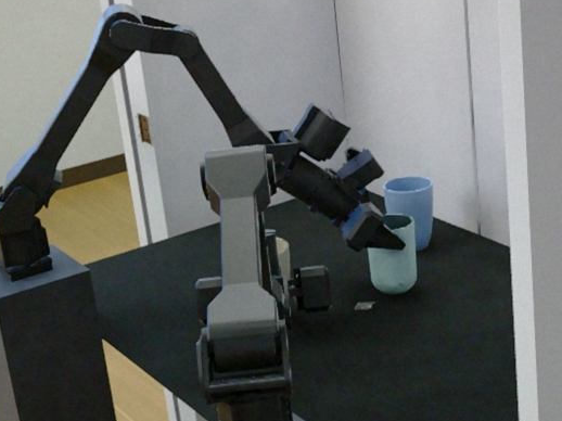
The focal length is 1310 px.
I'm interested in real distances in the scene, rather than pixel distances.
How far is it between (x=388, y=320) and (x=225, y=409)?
0.617 metres

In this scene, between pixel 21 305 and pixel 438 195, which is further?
pixel 438 195

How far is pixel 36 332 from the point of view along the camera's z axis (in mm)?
1816

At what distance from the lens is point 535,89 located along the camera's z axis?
92.9cm

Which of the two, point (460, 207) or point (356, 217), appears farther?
point (460, 207)

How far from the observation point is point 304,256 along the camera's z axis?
6.972 feet

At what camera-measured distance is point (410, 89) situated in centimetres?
220.7

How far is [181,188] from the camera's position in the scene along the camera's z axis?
2.286m

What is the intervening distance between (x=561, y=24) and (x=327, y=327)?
990 mm

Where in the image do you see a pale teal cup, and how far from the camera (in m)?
(383, 264), 1.905 m

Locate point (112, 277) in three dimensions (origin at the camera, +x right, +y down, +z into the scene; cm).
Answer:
(-27.3, 10.8, 213.5)

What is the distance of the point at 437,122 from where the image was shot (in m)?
2.158

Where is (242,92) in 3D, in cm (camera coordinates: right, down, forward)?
(-6.7, -20.6, 230.5)

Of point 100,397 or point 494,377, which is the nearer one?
point 494,377

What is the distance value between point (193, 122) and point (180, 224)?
181mm

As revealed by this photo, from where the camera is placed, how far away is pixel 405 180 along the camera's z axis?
211.5 centimetres

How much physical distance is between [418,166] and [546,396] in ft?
4.126

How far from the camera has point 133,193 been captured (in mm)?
2345
